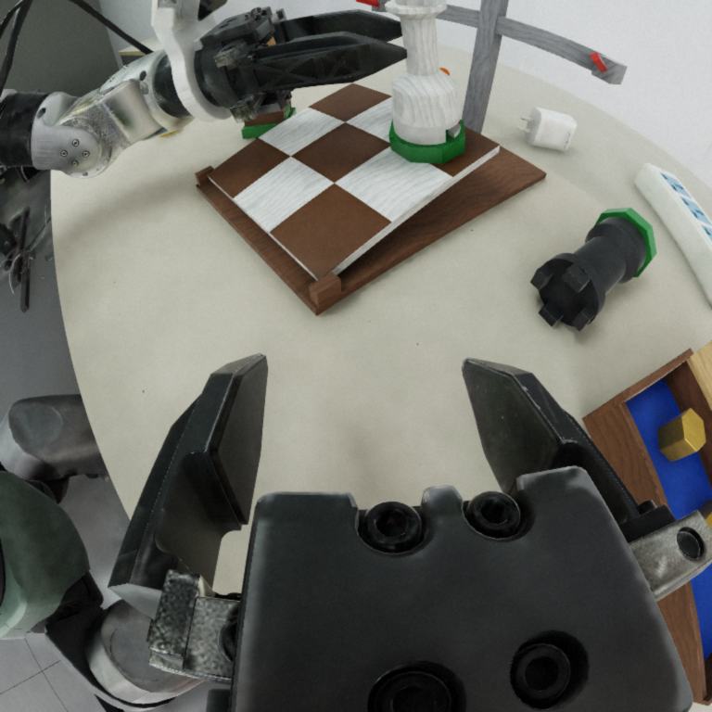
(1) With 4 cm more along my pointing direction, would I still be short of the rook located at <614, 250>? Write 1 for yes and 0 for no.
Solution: 1
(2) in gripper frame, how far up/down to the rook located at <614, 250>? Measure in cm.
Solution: 3.3 cm up
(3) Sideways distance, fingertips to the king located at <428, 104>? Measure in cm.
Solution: 3.9 cm right
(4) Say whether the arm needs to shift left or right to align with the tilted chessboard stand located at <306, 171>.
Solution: left
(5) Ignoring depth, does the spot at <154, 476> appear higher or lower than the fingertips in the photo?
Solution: lower
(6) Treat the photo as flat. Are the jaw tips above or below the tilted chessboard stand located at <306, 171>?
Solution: below
